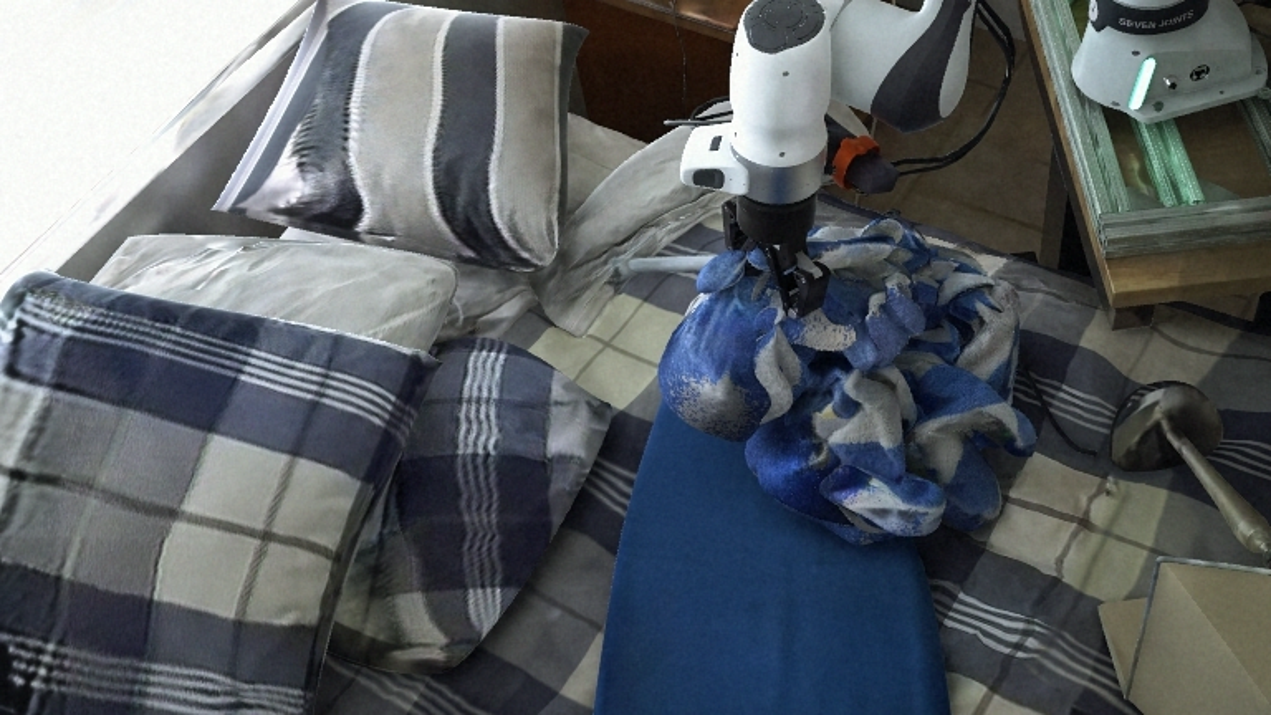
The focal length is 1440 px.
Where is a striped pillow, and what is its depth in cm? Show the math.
Location: (482, 144)
Endpoints: (277, 96), (567, 154)
Apparent size = sqrt((567 - 277)**2 + (154 - 96)**2) = 296 px
Physical size ~ 39.9 cm
Distance from the camera = focal length * physical size / apparent size = 1440 * 39.9 / 296 = 194.1 cm
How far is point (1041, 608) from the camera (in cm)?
149.1
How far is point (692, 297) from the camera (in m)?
1.830
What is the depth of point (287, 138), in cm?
185.0
